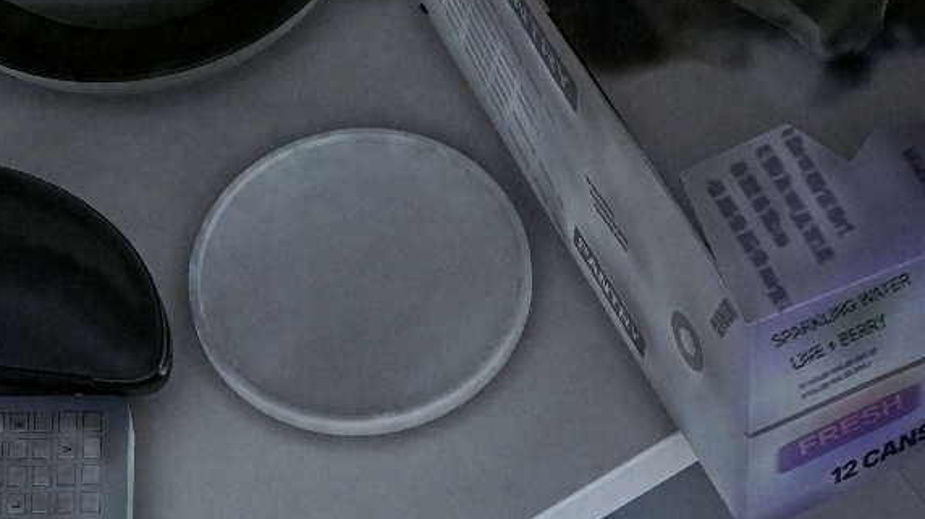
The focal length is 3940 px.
Q1. how wide would u say the round dish is
Report lengths in meters. Roughly is fine. Just the number.
A1. 0.1

